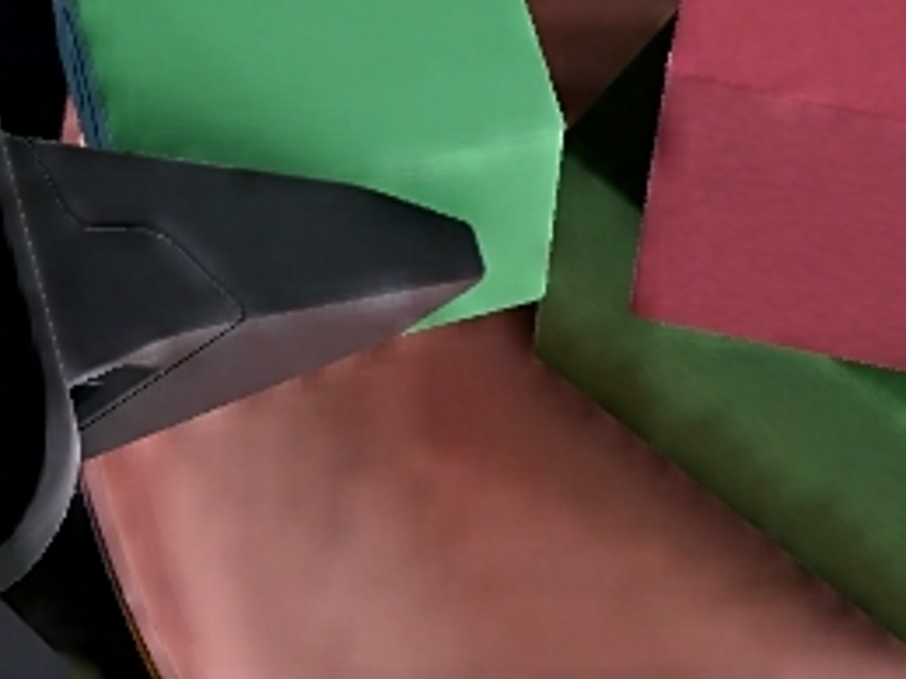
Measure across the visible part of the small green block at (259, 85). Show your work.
Real span: about 3.2 cm
Endpoints: (81, 126), (531, 24)
Span in the image = sqrt((531 - 81)^2 + (126 - 24)^2) = 461 px
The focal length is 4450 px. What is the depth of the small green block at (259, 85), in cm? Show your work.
Distance = focal length * real span / span in the image = 4450 * 3.2 / 461 = 30.9 cm
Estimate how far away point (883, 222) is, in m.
0.357
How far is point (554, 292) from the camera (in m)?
0.418
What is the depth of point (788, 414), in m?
0.401
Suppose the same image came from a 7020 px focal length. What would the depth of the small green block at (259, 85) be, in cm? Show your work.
Distance = focal length * real span / span in the image = 7020 * 3.2 / 461 = 48.7 cm
